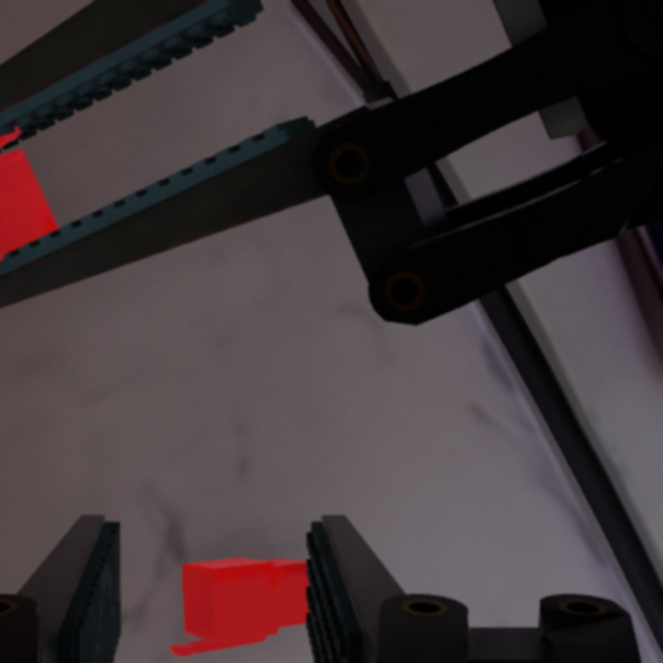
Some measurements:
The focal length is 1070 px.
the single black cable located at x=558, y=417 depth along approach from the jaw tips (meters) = 0.115
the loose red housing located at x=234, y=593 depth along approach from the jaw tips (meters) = 0.044
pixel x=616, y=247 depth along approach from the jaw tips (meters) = 0.148
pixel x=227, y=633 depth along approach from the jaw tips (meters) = 0.041
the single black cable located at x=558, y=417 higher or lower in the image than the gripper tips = higher
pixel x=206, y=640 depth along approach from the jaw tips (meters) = 0.049
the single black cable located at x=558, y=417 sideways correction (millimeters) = 102 right
